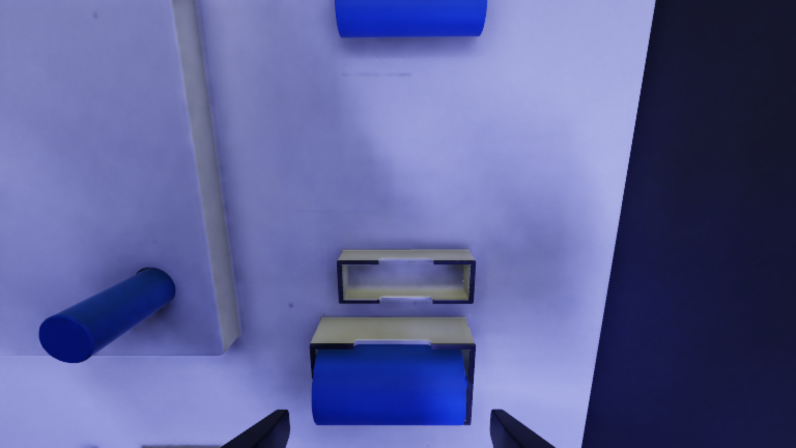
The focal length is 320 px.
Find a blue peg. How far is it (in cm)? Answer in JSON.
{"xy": [80, 331], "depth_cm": 9.4}
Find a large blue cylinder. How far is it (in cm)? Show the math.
Pixel: (405, 379)
Endpoints: (312, 384), (467, 384)
Apparent size = 467 − 312 = 155 px
Actual size ≈ 5.8 cm
Depth = focal length × actual size ÷ apparent size = 320 × 5.8 ÷ 155 = 12.0 cm
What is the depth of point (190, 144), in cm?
11.6
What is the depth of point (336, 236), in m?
0.139
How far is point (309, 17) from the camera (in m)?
0.119
